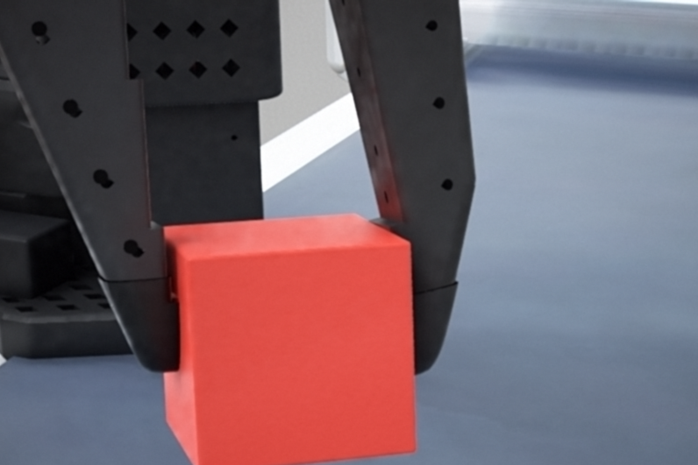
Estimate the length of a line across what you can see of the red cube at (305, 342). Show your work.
Real size ≈ 3.1 cm
Edge pixels: (180, 351), (412, 335)
Size in pixels = √((412 − 180)² + (351 − 335)²) = 233 px
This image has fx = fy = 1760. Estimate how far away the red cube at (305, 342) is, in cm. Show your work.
Depth = focal length × real size ÷ size in pixels = 1760 × 3.1 ÷ 233 = 23.4 cm
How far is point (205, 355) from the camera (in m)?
0.229
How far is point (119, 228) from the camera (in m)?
0.231
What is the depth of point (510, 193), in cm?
60.6
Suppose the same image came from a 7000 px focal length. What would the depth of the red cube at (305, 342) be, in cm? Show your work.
Depth = focal length × real size ÷ size in pixels = 7000 × 3.1 ÷ 233 = 93.1 cm
